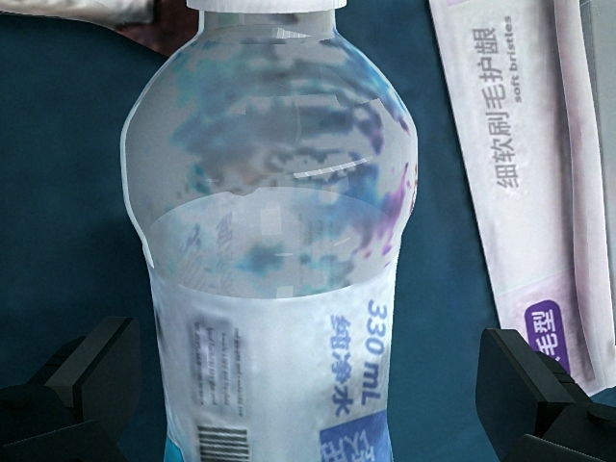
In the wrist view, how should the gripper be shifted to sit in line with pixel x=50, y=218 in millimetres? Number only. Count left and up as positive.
(62, 32)
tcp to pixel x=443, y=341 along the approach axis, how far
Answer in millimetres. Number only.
58
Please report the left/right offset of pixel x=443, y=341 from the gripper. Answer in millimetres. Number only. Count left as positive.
-45
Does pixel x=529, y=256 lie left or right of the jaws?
right
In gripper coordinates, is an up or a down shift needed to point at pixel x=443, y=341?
down
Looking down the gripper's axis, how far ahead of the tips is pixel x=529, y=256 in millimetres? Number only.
59
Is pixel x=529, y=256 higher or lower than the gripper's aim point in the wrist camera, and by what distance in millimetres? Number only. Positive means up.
8
